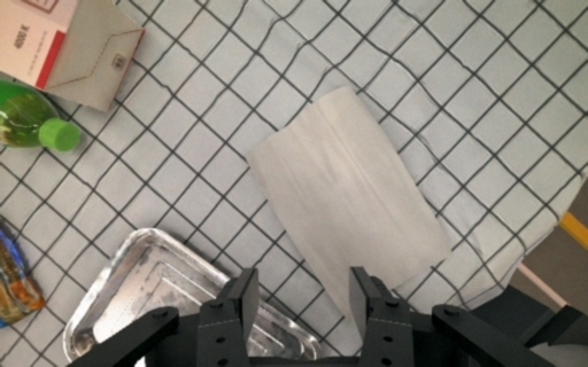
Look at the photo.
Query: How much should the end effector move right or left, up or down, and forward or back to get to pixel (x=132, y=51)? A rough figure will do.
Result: 19 cm to the left / 19 cm up / 17 cm forward
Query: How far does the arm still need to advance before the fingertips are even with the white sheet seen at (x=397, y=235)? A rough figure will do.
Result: About 17 cm
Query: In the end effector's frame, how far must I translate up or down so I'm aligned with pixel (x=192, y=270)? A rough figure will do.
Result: 6 cm down
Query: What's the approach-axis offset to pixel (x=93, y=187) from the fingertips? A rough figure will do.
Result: About 17 cm
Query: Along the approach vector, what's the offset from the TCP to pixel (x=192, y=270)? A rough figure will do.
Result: About 17 cm
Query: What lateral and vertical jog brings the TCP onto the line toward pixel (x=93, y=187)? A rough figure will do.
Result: 24 cm to the left / 4 cm up
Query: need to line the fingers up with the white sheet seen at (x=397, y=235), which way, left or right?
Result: Right
